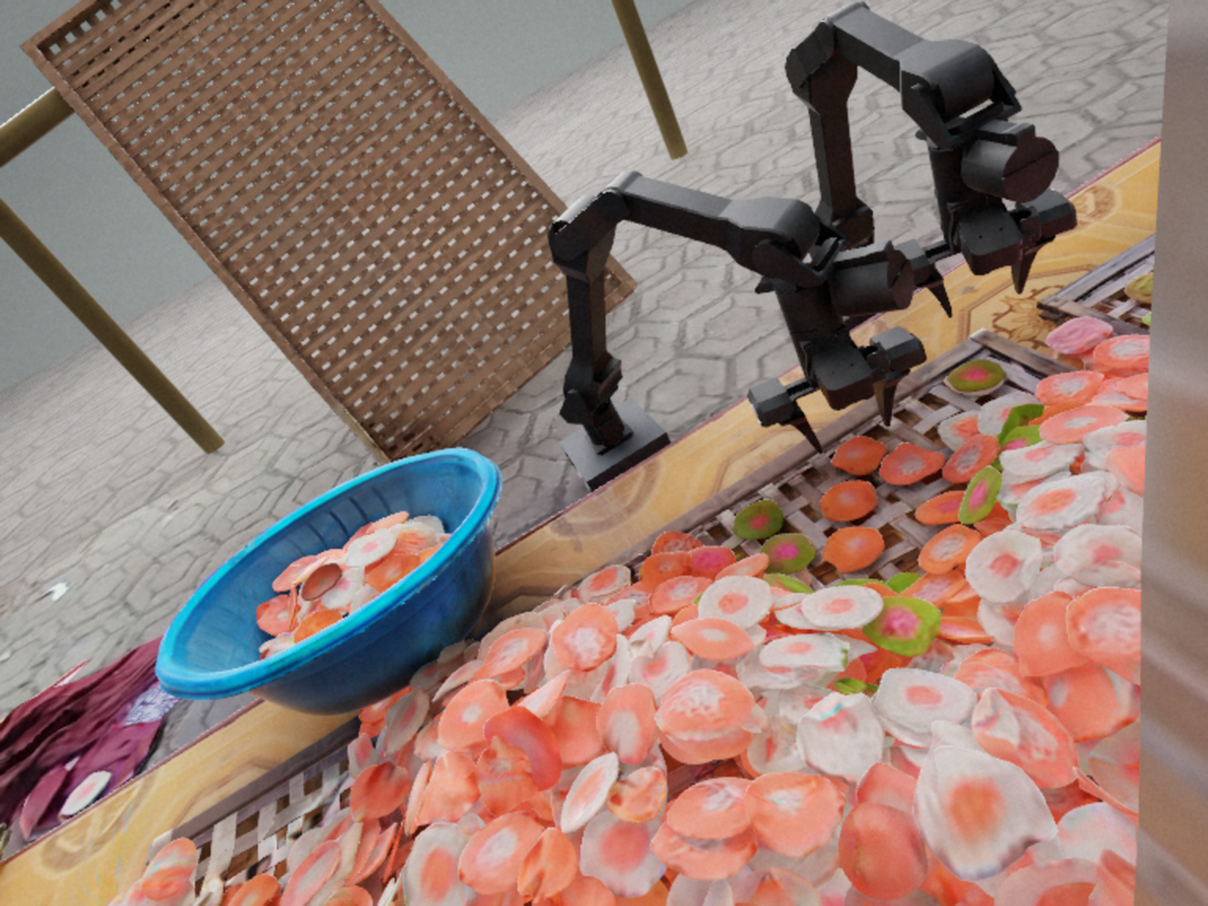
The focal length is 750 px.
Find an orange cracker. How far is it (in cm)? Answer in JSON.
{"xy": [661, 568], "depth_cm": 83.5}
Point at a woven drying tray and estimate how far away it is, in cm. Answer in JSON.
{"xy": [535, 364], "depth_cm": 146.5}
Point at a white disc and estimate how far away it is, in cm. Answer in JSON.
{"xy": [824, 607], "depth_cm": 64.3}
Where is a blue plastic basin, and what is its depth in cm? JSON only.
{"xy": [365, 640], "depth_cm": 78.5}
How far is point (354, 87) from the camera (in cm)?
154.9
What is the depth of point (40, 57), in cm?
153.4
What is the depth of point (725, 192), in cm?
189.5
